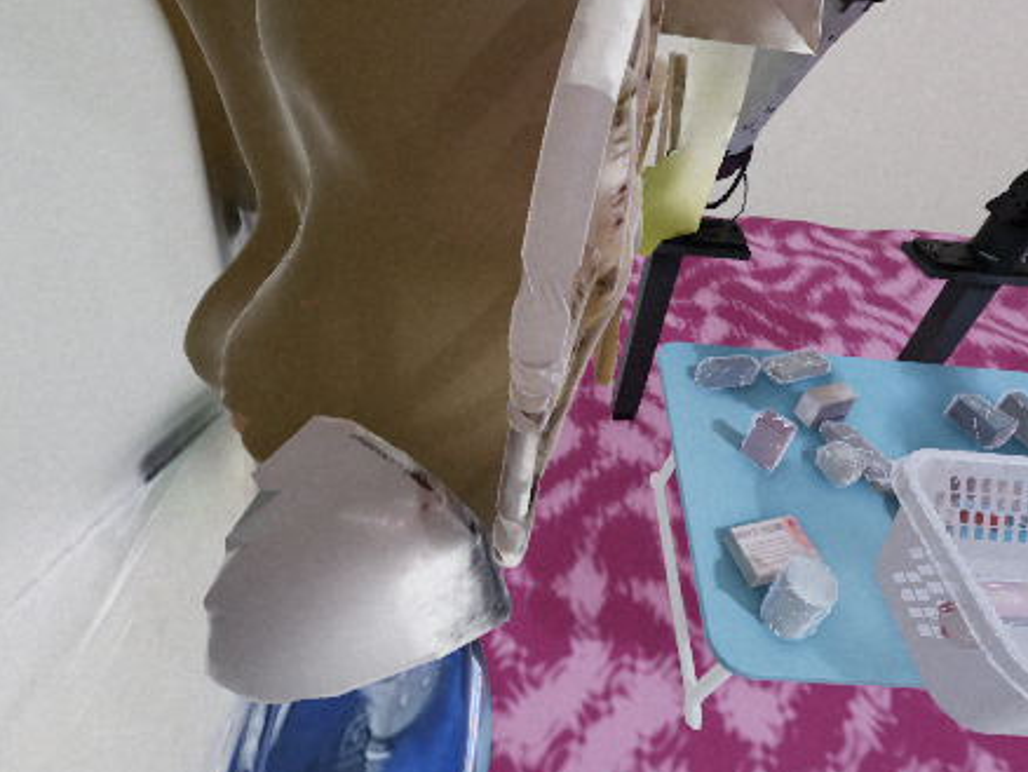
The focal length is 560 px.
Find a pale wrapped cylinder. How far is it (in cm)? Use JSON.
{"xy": [796, 618], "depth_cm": 44.8}
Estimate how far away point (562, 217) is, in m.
0.078
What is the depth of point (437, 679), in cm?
47.0
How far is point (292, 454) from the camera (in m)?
0.138
